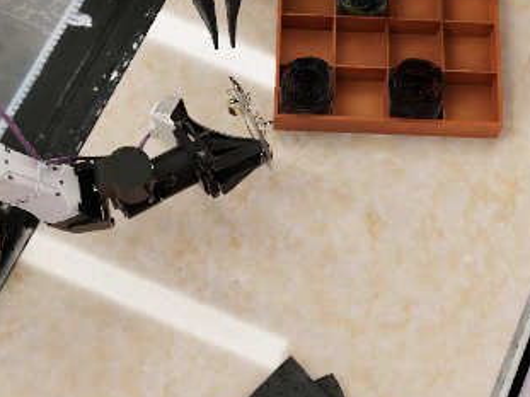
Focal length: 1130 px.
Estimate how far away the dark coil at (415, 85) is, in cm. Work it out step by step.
True size ≈ 9.2 cm
Opposite edges: (415, 58), (415, 119)
Size in pixels = 119 - 58 = 61 px
Distance from the camera = focal length * true size / size in pixels = 1130 * 9.2 / 61 = 170.4 cm
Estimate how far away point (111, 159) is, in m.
1.40
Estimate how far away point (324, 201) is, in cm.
170.4
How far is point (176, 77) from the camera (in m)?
1.76
